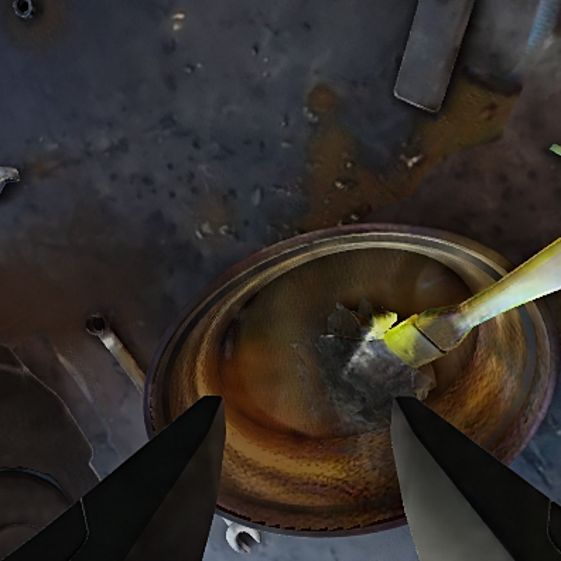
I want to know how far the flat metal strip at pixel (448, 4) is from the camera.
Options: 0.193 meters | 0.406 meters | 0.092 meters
0.193 meters
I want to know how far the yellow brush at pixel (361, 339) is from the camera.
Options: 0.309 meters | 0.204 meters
0.204 meters
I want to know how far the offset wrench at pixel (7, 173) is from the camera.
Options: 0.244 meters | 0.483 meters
0.244 meters
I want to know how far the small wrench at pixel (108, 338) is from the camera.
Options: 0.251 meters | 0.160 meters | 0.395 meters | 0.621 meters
0.251 meters
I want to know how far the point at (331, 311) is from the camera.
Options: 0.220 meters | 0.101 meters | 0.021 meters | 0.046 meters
0.220 meters
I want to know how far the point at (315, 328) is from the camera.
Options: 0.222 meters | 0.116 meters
0.222 meters
